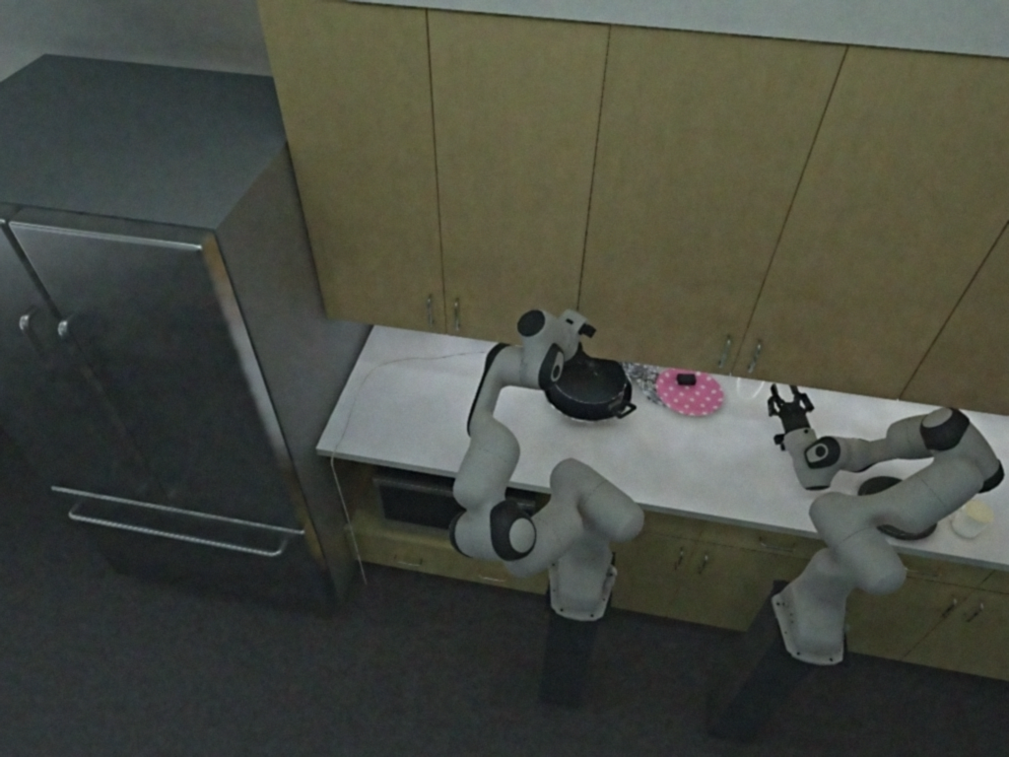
the cabinet door seen at x=691, y=281 z-depth: 6 ft
the door seen at x=517, y=104 z-depth: 5 ft
